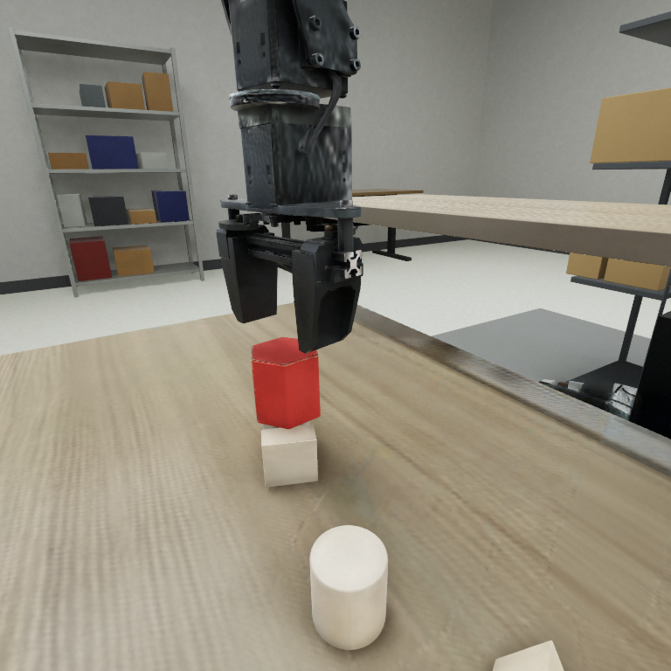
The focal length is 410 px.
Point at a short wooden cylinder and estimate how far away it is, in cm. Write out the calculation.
Pixel: (343, 598)
Opposite edges: (311, 587), (387, 587)
Size in the image = 387 - 311 = 76 px
Physical size: about 2.8 cm
Depth = focal length * physical size / size in the image = 410 * 2.8 / 76 = 15.1 cm
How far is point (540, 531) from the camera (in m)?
0.201
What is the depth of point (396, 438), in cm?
27.4
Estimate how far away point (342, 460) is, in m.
0.253
